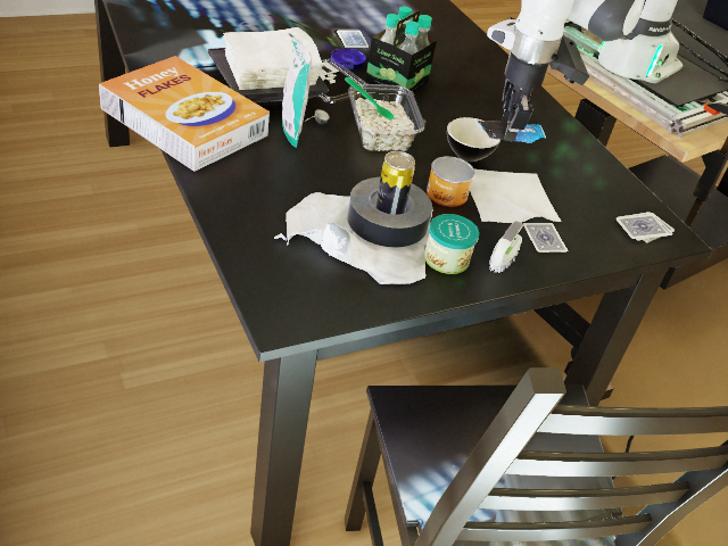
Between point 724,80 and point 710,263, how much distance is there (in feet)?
2.59

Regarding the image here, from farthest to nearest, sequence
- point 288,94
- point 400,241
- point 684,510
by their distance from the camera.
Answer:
point 288,94 > point 400,241 > point 684,510

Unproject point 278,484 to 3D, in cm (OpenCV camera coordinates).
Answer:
(-17.1, 41.9, 163.3)

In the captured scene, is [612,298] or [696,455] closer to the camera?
[696,455]

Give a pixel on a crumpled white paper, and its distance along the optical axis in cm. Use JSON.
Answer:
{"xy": [323, 229], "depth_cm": 152.0}

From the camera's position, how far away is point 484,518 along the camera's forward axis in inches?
56.67

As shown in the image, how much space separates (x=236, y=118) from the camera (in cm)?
164.8

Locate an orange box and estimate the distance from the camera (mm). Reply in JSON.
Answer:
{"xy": [141, 100], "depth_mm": 1651}

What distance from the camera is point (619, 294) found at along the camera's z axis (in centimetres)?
174.7

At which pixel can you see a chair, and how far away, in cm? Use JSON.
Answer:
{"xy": [511, 494], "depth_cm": 116.7}

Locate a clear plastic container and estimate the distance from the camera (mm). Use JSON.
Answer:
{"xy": [389, 92], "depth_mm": 1826}

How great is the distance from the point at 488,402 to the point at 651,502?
0.45 meters

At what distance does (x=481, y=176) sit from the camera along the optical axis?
67.22 inches

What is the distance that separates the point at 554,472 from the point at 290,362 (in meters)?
0.49

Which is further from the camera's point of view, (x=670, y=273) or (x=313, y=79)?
(x=670, y=273)

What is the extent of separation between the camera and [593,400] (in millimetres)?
1966

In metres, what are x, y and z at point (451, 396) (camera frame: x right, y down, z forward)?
(0.173, 0.246, 1.638)

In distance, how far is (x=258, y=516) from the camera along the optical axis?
1743mm

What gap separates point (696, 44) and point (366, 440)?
140.7 cm

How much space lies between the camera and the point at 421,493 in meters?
1.46

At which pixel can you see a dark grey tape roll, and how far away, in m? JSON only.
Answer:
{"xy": [420, 204], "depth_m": 1.538}

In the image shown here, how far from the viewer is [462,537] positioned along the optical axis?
128.9 cm
